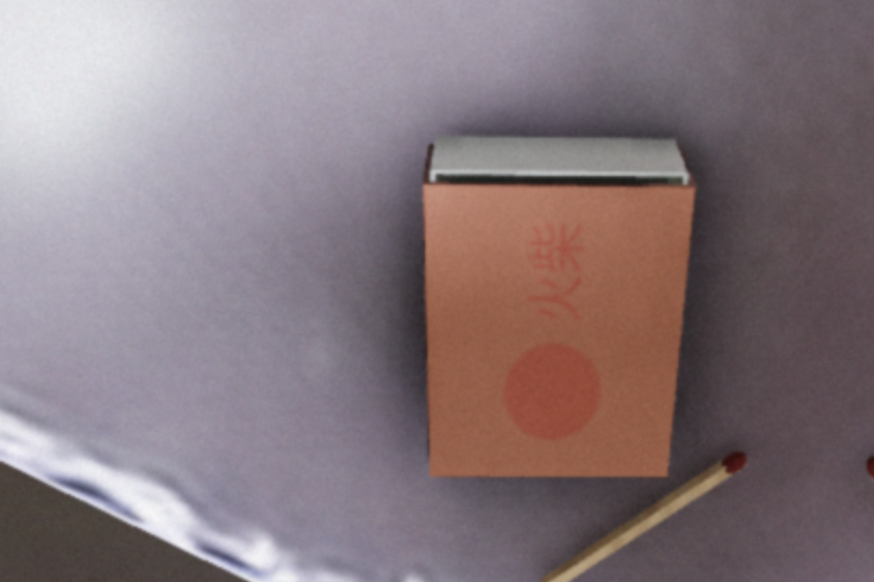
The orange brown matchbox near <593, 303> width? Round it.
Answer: Width-wise, the orange brown matchbox near <593, 303> comes in at 4 centimetres.
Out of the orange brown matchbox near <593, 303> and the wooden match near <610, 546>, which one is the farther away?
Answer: As for the orange brown matchbox near <593, 303> and the wooden match near <610, 546>, the farther away is the wooden match.
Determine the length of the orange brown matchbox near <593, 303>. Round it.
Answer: The maximum extent of the orange brown matchbox near <593, 303> is roughly 5 centimetres.
